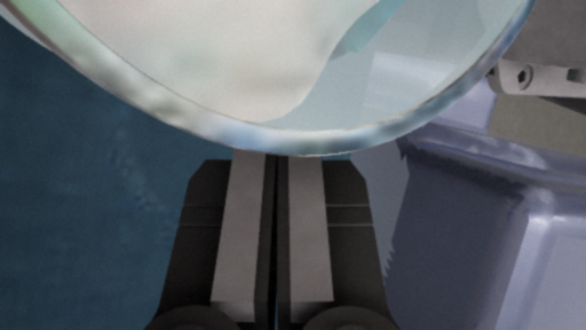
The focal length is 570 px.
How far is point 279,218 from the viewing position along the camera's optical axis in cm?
7.6

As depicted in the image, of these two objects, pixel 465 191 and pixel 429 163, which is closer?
pixel 465 191

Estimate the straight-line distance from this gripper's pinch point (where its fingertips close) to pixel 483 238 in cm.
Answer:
37.7

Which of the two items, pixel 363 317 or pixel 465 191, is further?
pixel 465 191

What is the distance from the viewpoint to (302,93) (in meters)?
0.074

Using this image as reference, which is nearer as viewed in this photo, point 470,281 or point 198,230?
point 198,230

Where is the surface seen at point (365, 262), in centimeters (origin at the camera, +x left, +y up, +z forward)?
(-1.0, -1.3, 7.5)

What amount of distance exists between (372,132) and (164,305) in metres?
0.037

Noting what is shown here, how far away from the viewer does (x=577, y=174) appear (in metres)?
0.547

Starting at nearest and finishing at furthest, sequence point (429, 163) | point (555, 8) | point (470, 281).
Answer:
point (555, 8), point (470, 281), point (429, 163)

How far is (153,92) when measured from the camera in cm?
6.3

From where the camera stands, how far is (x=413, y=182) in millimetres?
504

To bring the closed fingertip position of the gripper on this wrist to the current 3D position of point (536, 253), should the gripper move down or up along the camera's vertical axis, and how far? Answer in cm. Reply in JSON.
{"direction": "down", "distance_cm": 6.0}

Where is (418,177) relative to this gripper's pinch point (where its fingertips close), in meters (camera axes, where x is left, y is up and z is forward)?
(-0.113, -0.005, 0.405)

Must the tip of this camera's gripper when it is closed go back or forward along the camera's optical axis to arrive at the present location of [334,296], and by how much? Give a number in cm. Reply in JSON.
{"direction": "back", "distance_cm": 2.4}

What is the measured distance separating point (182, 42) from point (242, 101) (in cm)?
1.0

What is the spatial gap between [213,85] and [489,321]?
0.418 m

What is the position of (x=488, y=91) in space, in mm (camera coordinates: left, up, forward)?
(-315, 119, 915)

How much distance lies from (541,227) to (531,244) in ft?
0.048

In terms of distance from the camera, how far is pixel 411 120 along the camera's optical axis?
0.087 metres

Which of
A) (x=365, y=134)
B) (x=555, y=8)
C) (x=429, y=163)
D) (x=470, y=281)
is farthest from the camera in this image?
(x=429, y=163)

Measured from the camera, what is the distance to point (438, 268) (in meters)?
0.471

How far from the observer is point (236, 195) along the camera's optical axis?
8.0cm

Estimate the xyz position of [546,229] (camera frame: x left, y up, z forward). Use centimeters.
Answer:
(-18.6, -4.7, 41.6)

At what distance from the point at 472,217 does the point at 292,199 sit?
39.8 cm

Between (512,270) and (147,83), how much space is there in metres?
0.412

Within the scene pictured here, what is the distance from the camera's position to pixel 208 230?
80mm
